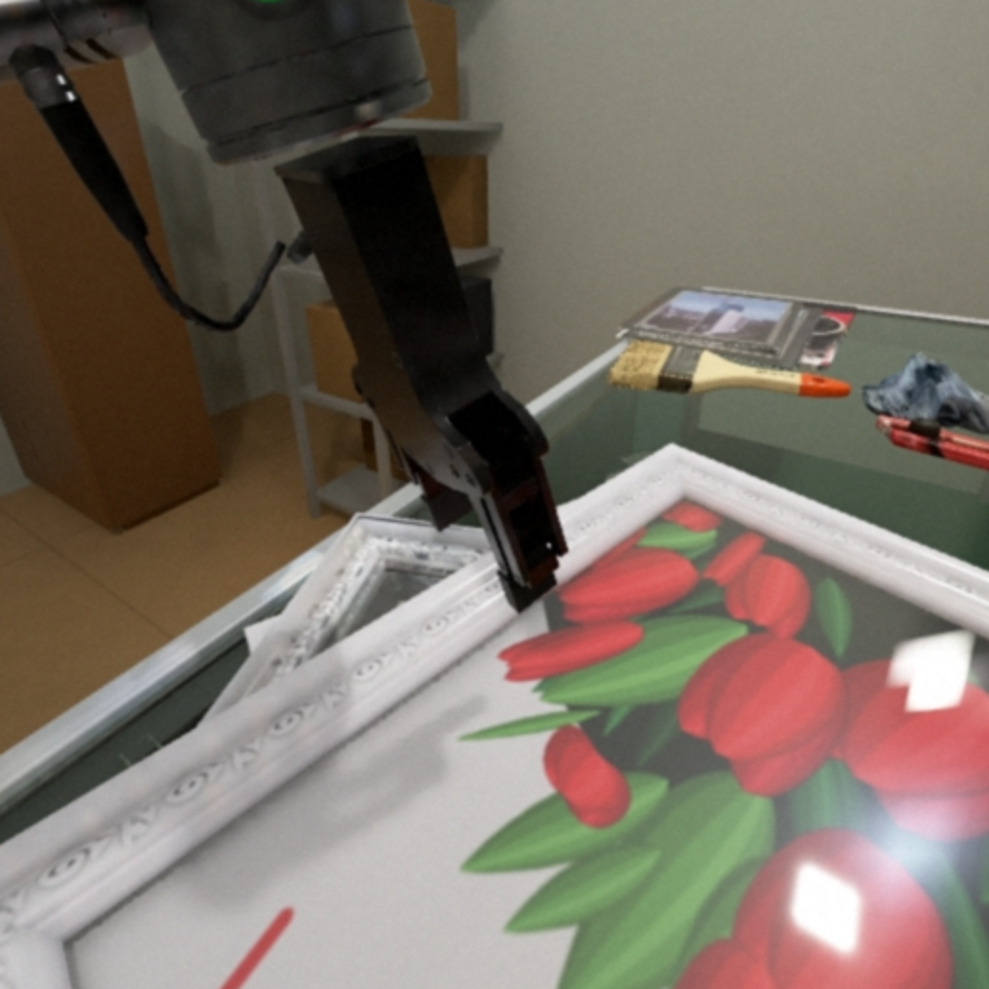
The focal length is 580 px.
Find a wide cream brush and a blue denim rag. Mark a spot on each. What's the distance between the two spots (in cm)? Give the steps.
Wide cream brush: pixel (704, 370), depth ≈ 60.9 cm
Blue denim rag: pixel (921, 398), depth ≈ 52.1 cm
Gap in the image plane ≈ 16.6 cm
Depth gap = 60.9 − 52.1 = 8.8 cm
Distance = √(gap in the image plane² + depth gap²) = √(16.6² + 8.8²) = 18.8 cm
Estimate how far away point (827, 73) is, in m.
1.50
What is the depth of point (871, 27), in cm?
141.8
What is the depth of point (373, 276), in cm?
14.2
